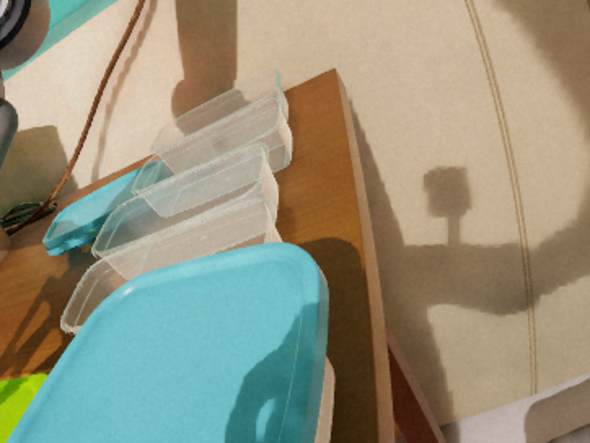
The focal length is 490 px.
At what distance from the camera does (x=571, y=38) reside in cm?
47.2

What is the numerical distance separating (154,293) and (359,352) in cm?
9.3

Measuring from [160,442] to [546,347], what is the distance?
0.828m

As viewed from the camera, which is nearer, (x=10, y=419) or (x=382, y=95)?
(x=10, y=419)

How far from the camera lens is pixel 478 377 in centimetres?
82.8

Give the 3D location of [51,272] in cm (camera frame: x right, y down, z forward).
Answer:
(-23.2, 5.6, 43.3)

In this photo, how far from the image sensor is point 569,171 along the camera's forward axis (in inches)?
22.61

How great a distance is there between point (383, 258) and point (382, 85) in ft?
0.800

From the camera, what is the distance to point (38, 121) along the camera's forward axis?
54.6 centimetres

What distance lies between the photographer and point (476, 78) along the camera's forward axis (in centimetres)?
50.5

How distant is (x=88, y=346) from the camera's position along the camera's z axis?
0.193m

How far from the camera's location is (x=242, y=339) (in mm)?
159

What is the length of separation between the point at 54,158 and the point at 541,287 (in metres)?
0.727

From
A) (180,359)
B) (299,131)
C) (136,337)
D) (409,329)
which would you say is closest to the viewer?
(180,359)

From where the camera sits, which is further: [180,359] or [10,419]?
[10,419]

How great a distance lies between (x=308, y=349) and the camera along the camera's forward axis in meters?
0.139

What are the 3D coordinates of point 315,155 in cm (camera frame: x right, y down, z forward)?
(1.6, -5.0, 37.4)
